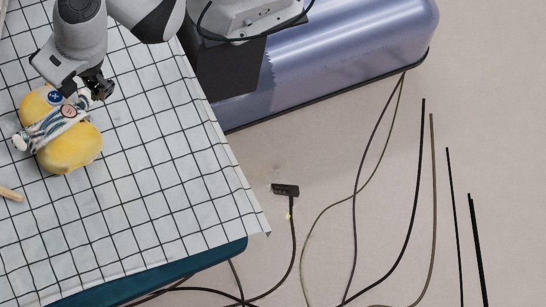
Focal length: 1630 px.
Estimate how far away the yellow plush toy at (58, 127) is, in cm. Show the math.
True span ≈ 15.3 cm
Edges: (19, 118), (102, 139)
Apparent span = sqrt((102 - 19)^2 + (139 - 118)^2) = 86 px
Depth = focal length * true span / apparent span = 1630 * 15.3 / 86 = 290.0 cm
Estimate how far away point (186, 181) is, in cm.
295.3
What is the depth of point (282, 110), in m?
3.624
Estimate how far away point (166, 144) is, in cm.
297.6
